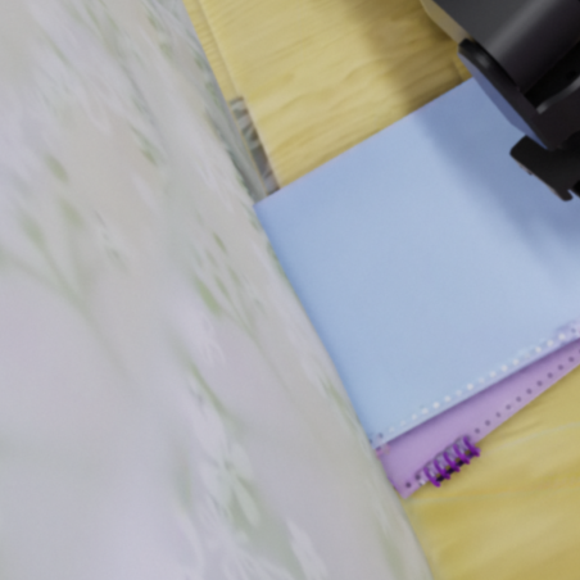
### What's the 3D distance the spot at pixel 365,407 to the purple spiral binder at 430,447?
They're about 2.2 in apart.

### Tell me the distance between the camera and the spot at pixel 475,41.
Around 21.3 in.

### Guess how far the purple spiral binder at 430,447 is from the lens.
28.7 in, roughly.

### From this vantage point, how far off is the spot at pixel 386,370?
About 29.1 in from the camera.

### Would the spot at pixel 449,162 be more than 40 in from the camera in this shot?
No

### How far is the light blue spiral binder at 493,282 from where the picture was taken?
Estimated at 28.4 in.

### Is it more than 70 in from the camera to the spot at pixel 365,407?
No

